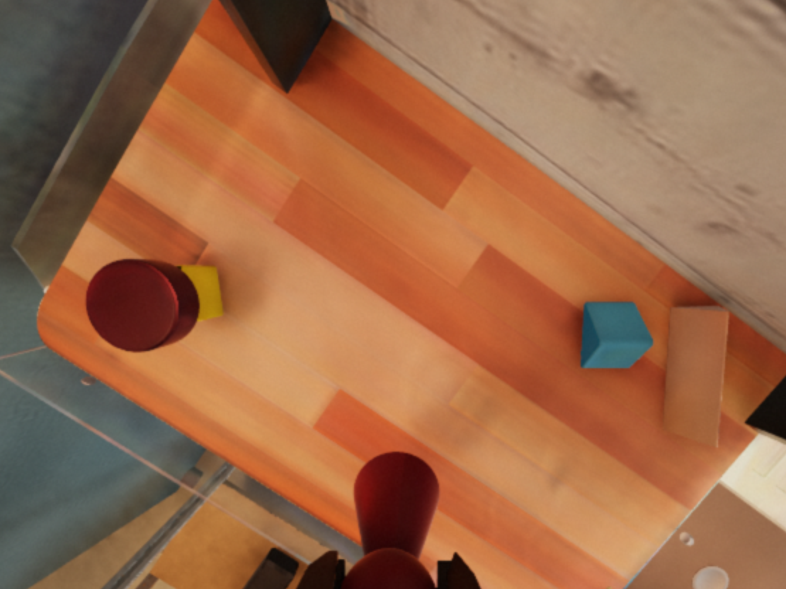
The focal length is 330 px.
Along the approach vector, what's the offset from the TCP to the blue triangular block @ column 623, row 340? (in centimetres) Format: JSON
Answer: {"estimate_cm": 7.7}
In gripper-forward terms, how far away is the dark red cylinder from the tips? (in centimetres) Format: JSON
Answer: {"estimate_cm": 5.2}
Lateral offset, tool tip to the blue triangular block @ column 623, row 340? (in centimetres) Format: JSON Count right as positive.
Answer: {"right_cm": 11.8}
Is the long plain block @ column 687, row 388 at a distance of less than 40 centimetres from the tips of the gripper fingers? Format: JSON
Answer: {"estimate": true}
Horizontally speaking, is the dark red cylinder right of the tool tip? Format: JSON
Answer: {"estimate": false}
